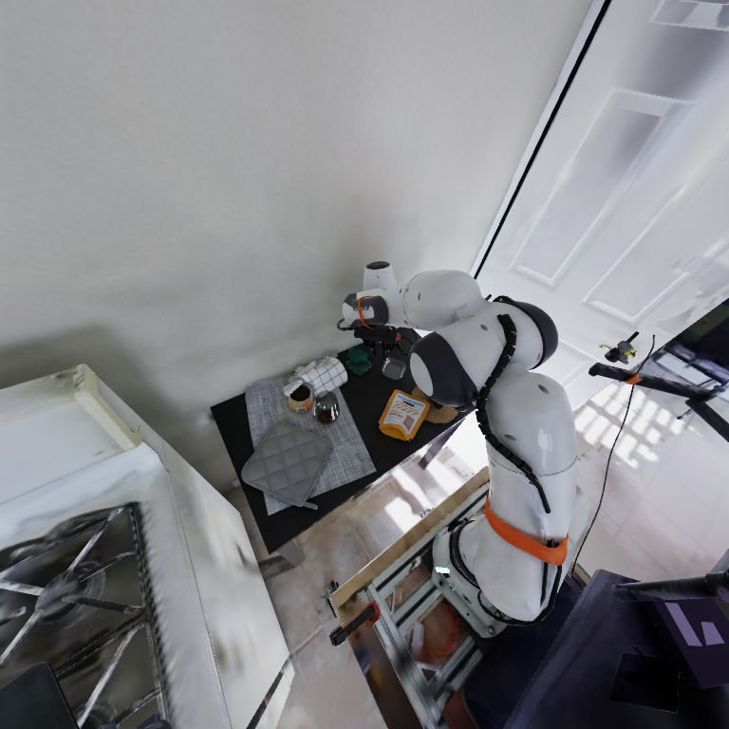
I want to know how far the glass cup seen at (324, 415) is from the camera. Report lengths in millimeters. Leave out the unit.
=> 859
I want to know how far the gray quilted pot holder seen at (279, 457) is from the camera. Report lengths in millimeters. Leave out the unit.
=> 842
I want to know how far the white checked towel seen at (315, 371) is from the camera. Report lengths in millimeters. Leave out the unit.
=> 978
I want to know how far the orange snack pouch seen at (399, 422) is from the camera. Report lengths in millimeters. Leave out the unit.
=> 917
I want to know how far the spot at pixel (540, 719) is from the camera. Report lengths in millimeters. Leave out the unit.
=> 485
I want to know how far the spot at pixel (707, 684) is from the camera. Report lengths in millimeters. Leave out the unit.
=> 511
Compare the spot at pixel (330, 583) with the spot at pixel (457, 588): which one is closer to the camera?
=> spot at pixel (457, 588)
